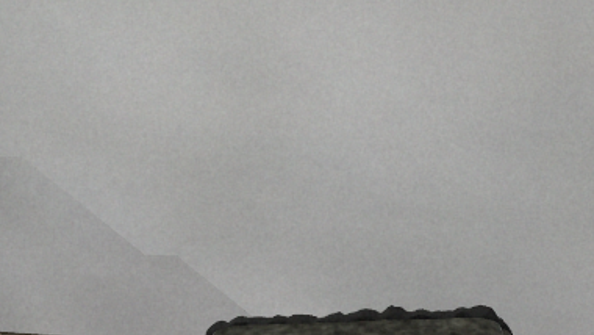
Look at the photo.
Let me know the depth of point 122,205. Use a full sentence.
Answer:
The photo places point 122,205 at a depth of 54.2 centimetres.
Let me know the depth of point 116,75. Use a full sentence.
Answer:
The photo places point 116,75 at a depth of 49.8 centimetres.
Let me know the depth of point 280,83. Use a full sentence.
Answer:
The photo places point 280,83 at a depth of 45.8 centimetres.
